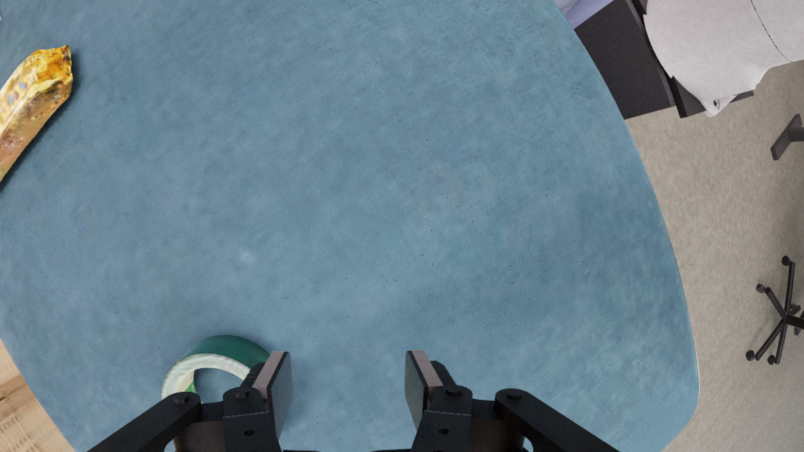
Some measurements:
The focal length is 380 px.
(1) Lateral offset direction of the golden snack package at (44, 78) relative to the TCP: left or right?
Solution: Left
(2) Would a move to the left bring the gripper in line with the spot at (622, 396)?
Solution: No
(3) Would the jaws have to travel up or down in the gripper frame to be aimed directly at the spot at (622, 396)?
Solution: Down
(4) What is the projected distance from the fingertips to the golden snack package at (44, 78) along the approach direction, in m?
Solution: 0.118 m
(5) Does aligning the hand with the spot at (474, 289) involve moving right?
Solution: Yes
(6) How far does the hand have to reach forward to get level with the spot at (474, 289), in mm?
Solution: 157 mm
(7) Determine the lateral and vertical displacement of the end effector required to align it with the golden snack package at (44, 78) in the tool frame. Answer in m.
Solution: Left 0.285 m; up 0.208 m
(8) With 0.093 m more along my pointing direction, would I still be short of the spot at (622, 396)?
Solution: Yes
